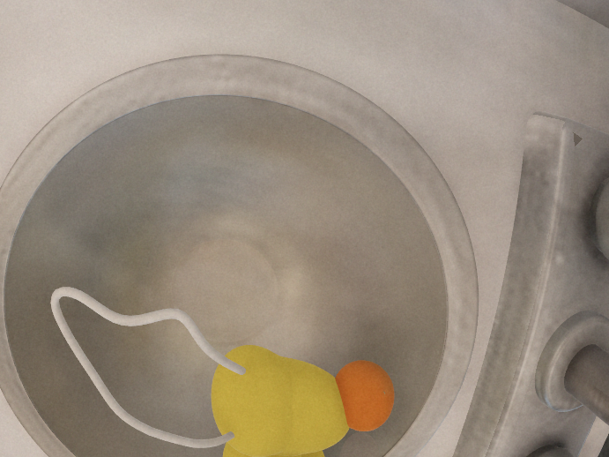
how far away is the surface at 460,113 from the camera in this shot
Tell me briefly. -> It's roughly 111 mm from the lens.
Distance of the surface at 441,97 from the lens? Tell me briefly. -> About 110 mm.
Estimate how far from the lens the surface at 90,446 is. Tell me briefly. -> Somewhere near 119 mm.
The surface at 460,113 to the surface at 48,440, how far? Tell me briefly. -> Somewhere around 172 mm.
